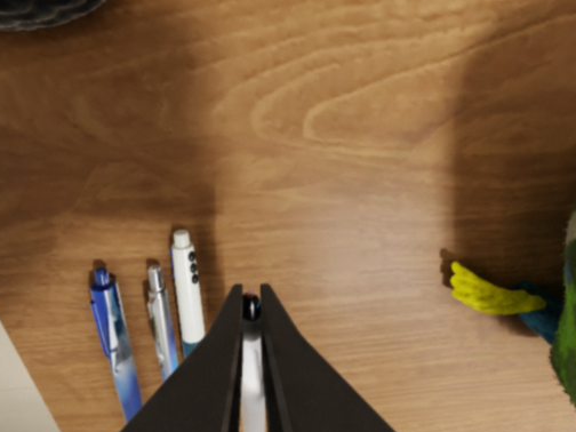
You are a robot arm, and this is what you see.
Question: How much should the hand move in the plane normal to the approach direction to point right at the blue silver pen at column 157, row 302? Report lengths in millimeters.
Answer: 45 to the left, 30 down

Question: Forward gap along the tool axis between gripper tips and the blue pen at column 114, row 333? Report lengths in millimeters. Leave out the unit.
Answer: 22

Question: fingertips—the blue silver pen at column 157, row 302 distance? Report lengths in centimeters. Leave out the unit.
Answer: 6.0

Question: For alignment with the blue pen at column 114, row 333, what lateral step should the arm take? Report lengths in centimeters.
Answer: 6.8 to the left

